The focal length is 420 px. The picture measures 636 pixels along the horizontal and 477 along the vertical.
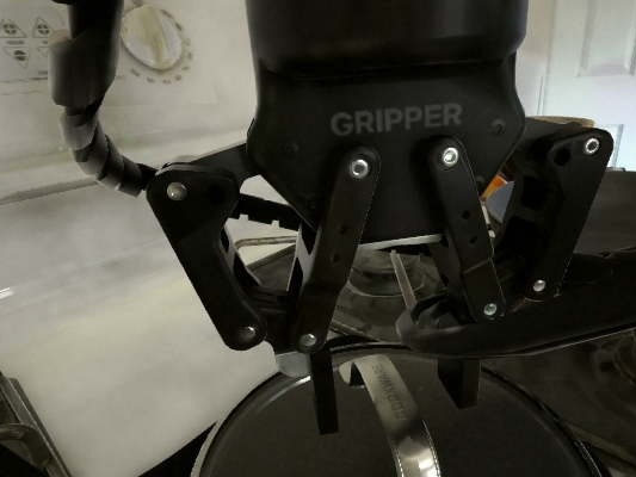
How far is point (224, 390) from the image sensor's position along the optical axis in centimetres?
26.1

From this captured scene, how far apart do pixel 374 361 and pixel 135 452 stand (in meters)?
0.14

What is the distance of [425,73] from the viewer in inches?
4.42

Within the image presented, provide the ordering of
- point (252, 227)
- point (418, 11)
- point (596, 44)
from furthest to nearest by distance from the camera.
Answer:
point (596, 44) > point (252, 227) > point (418, 11)

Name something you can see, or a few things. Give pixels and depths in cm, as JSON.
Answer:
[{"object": "oven knob", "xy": [165, 48], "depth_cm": 35.0}, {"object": "grate", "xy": [265, 259], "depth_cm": 42.5}]

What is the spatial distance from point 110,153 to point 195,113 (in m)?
0.30

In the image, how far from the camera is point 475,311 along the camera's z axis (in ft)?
0.46

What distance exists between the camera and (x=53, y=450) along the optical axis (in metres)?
0.23

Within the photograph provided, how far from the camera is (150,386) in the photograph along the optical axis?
27.1cm

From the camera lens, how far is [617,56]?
5.226 feet

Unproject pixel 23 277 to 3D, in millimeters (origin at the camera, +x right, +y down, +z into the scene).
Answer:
(-239, 32, 353)

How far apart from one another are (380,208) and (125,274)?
1.123 ft

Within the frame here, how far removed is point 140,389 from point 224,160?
0.682 feet

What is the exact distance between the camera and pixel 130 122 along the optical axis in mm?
345

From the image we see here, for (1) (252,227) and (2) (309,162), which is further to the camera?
(1) (252,227)

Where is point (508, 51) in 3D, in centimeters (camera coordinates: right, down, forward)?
(4.6, -4.5, 10.0)

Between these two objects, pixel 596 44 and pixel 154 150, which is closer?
pixel 154 150

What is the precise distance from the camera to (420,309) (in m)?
0.15
